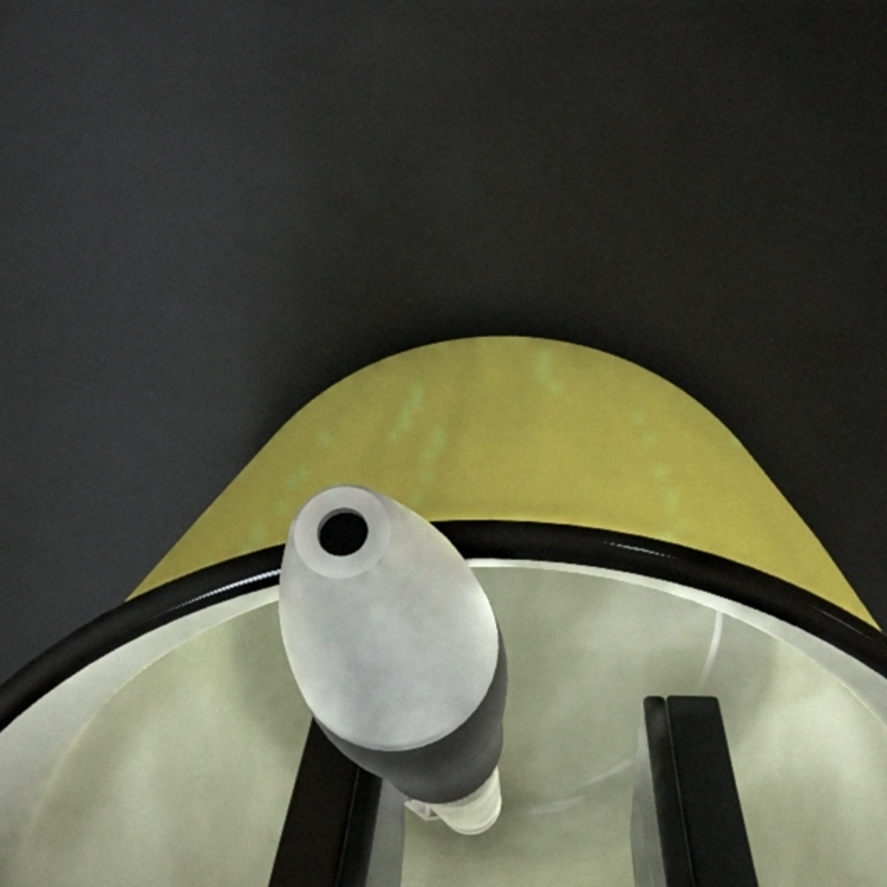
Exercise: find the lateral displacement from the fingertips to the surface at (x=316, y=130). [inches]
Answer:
1.1 in left.
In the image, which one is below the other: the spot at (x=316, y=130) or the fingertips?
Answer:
The fingertips.
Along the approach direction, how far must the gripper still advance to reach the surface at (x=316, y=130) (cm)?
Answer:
7.1 cm.
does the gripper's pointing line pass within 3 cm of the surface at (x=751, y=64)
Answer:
No.
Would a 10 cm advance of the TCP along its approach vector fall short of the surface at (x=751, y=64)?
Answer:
No.
